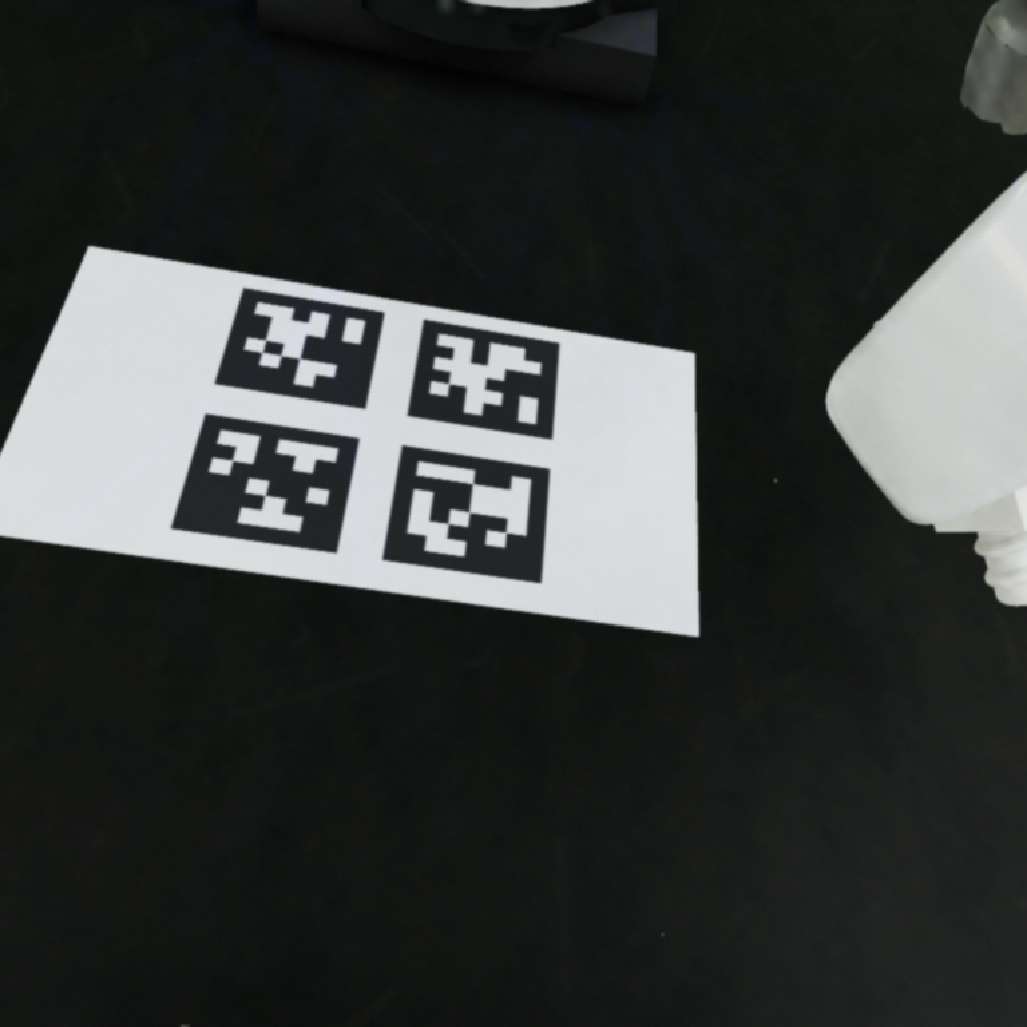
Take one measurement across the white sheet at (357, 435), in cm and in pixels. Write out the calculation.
Real size ≈ 21.0 cm
Endpoints: (28, 388), (696, 485)
Apparent size = sqrt((696 - 28)^2 + (485 - 388)^2) = 675 px
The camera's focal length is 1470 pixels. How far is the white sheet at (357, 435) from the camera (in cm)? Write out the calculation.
Distance from the camera = focal length * real size / apparent size = 1470 * 21.0 / 675 = 45.7 cm
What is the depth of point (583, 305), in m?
0.535
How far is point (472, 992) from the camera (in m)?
0.357
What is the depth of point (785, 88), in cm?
66.5
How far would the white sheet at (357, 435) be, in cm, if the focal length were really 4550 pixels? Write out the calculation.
Distance from the camera = focal length * real size / apparent size = 4550 * 21.0 / 675 = 141.6 cm
